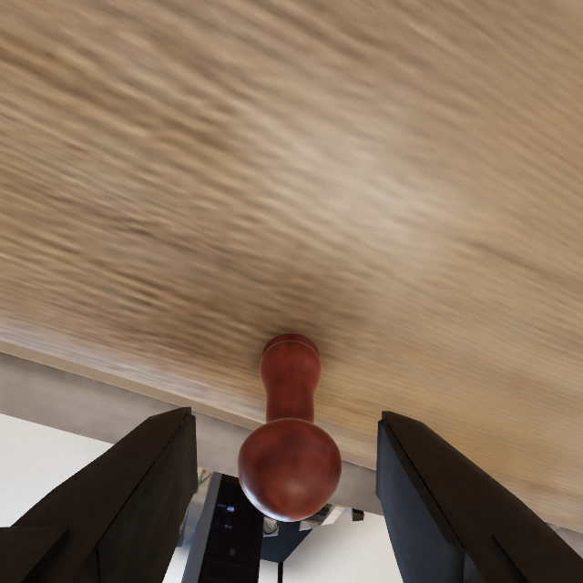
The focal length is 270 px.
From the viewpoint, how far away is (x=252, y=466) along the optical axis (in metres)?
0.067

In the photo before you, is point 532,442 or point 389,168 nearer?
point 389,168

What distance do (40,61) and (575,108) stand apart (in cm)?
15.1

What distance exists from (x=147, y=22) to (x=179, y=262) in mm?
66

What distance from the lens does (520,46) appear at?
0.073m

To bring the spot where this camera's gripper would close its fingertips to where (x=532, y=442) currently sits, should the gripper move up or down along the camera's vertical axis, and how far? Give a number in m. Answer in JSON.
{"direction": "down", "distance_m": 0.032}

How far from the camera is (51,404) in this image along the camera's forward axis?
0.122 meters

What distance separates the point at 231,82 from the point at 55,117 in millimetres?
53

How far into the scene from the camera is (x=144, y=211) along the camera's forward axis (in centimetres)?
9.2

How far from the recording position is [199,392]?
0.126 meters

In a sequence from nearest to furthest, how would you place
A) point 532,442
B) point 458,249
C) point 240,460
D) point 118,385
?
point 240,460
point 458,249
point 118,385
point 532,442

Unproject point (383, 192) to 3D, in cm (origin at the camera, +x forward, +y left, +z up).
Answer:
(8.9, -3.0, 3.2)

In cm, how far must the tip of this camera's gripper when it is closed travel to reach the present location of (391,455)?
2.9

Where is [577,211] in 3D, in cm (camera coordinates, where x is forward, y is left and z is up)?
(9.1, -9.5, 2.6)

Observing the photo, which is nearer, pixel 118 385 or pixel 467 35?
pixel 467 35

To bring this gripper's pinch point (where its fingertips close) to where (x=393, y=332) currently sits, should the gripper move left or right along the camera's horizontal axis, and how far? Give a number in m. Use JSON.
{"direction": "right", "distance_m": 0.043}

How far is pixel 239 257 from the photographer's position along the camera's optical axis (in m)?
0.098

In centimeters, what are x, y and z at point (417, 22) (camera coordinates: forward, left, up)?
(7.1, -3.3, 7.0)

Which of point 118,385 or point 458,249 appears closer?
point 458,249

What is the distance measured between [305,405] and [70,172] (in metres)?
0.105

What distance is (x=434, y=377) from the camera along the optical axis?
0.121m

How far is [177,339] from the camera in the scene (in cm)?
11.3

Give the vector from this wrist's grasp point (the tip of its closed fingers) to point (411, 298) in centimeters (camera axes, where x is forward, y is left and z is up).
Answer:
(2.7, -4.7, 4.2)

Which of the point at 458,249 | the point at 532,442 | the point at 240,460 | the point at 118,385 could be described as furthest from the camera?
the point at 532,442

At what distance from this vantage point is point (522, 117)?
0.080 meters

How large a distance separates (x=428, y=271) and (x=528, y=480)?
14.8 centimetres

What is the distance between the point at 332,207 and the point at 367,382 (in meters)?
0.078
